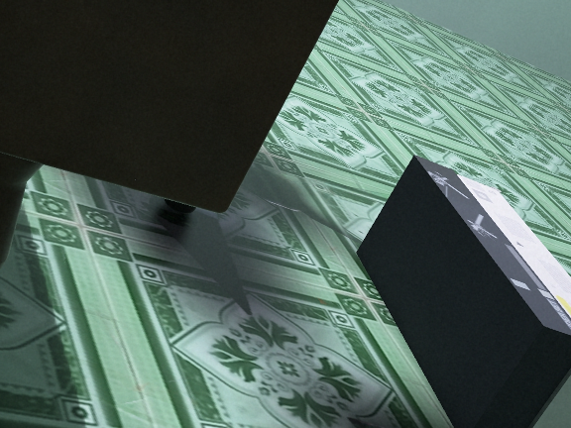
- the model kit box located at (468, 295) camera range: 0.968 m
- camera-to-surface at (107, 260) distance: 0.891 m
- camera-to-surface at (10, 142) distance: 0.559 m
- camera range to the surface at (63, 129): 0.566 m
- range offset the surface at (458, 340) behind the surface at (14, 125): 0.406 m
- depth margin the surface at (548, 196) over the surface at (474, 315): 0.850 m
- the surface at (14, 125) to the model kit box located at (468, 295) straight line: 0.525 m
